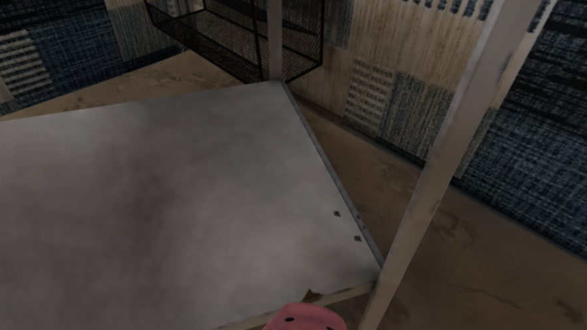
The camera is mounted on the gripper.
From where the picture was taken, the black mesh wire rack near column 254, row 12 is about 34.7 cm away.
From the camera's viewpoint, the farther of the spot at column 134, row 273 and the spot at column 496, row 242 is the spot at column 496, row 242.
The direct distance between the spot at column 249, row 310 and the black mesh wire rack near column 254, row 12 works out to 30.7 cm.
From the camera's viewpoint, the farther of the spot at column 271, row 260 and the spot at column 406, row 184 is the spot at column 406, row 184.
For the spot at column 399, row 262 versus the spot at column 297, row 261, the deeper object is the spot at column 297, row 261.
